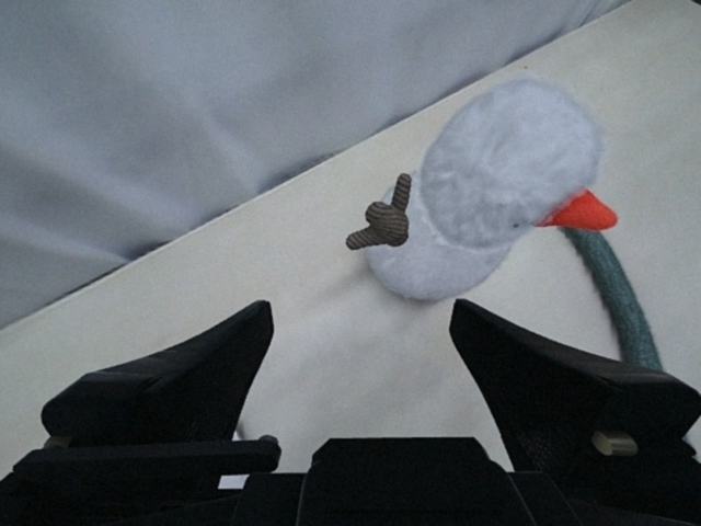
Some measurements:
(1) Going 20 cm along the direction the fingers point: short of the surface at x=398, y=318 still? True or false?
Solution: false
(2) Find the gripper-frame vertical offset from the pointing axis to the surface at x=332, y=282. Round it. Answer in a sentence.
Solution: The up/down offset of the surface at x=332, y=282 from the tool axis, in the gripper's own frame, is 5 cm down.
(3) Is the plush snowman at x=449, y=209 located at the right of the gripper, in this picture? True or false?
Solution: true
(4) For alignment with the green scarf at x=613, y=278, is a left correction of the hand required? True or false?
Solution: false
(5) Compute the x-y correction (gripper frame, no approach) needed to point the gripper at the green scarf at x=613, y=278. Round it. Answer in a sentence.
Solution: The alignment correction needed for the green scarf at x=613, y=278 in the gripper's own frame is 30 cm to the right and 4 cm down.
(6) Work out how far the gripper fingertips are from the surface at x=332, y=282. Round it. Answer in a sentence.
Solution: From the end effector fingertips to the surface at x=332, y=282 it is 17 cm.
